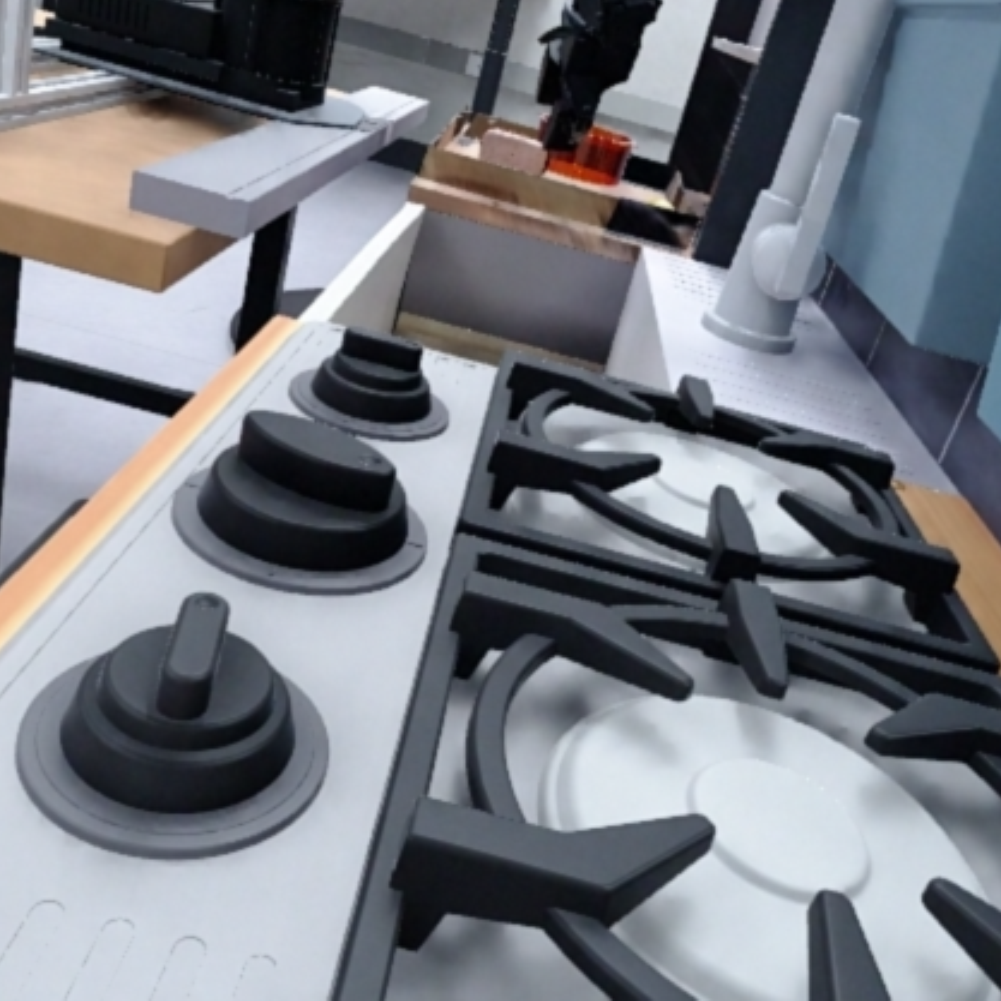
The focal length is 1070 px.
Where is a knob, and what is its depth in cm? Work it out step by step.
Position in the image: (195, 716)
Edge pixels: (88, 786), (270, 662)
Size in the image = sqrt((270 - 88)^2 + (786 - 662)^2) = 220 px
Physical size: about 3.2 cm
Distance = focal length * physical size / size in the image = 1070 * 3.2 / 220 = 15.6 cm
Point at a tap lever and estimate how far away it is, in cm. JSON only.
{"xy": [788, 270], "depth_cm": 49.6}
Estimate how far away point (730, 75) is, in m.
0.975
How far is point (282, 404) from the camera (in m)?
0.306
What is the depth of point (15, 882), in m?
0.144
